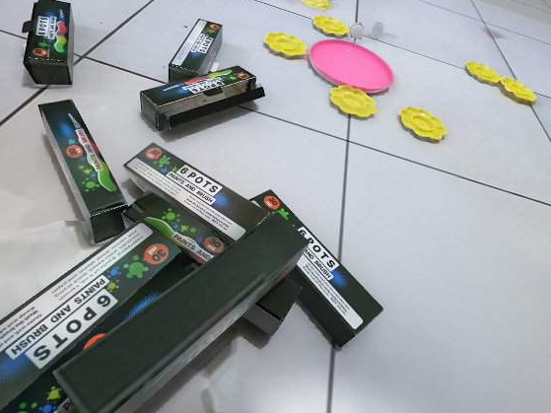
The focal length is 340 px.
For this image, determine the depth of point (x=517, y=390). Use cm. A rough figure will do. Just the number.
33
distance from camera to the open box at (x=171, y=98), in cm? A rough figure will do. Just the number.
42
Tell me the distance between the camera and the pink shallow disc at (x=327, y=58). Use cm. A rough figure will do. Just the number.
66
What's the depth of the yellow flower-shaped dish at (x=368, y=104) in this frame, in cm? A rough figure will do. Just the number.
58
Which is further into the scene, point (x=488, y=66) or point (x=308, y=92)?
point (x=488, y=66)
Depth to point (x=169, y=262), please. Use cm. A rough figure will do. Just the number.
24
